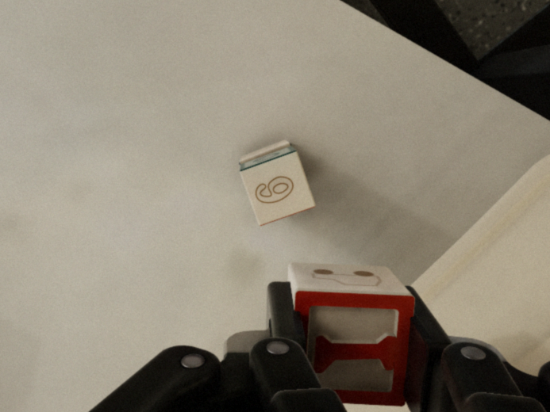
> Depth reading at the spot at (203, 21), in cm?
33.0 cm
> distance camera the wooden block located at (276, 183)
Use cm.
28.7 cm
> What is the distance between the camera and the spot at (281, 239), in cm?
35.5 cm
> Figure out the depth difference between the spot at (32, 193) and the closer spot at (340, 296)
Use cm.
19.4 cm
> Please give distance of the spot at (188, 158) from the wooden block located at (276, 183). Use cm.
7.8 cm
